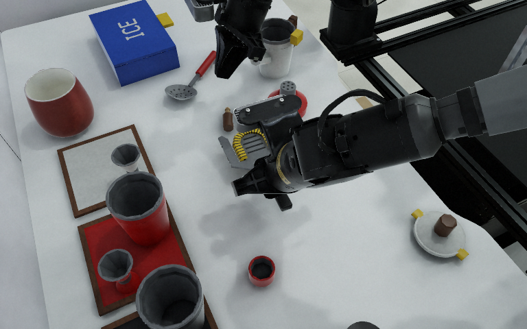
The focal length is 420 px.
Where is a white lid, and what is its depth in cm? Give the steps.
Position in the image: (437, 237)
Edge pixels: (413, 229), (465, 238)
Span in the image = √((465 - 413)² + (238 - 229)²) = 53 px
Real span ≈ 7.2 cm
Depth = focal length × real span / span in the image = 420 × 7.2 / 53 = 57.1 cm
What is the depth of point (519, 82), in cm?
31.3
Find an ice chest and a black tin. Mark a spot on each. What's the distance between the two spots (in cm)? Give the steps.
Ice chest: at (117, 33), depth ≈ 79.4 cm
Black tin: at (159, 299), depth ≈ 50.3 cm
Offset in the image plane ≈ 43.9 cm
Depth offset = 79.4 - 50.3 = 29.1 cm
Straight-line distance = √(offset in the image plane² + depth offset²) = √(43.9² + 29.1²) = 52.7 cm
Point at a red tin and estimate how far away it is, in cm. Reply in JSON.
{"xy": [136, 218], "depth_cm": 50.7}
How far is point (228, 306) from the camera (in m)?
0.54
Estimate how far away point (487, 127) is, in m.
0.32
